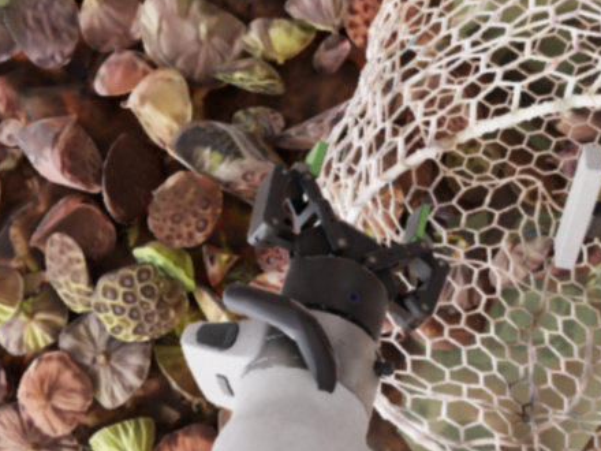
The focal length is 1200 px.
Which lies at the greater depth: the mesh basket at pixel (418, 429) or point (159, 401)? point (159, 401)
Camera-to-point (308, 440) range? approximately 0.70 m
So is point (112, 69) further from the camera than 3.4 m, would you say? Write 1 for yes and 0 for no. 0
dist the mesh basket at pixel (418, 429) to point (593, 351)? approximately 0.51 m
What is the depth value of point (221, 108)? approximately 1.76 m
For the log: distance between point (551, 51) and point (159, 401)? approximately 0.74 m
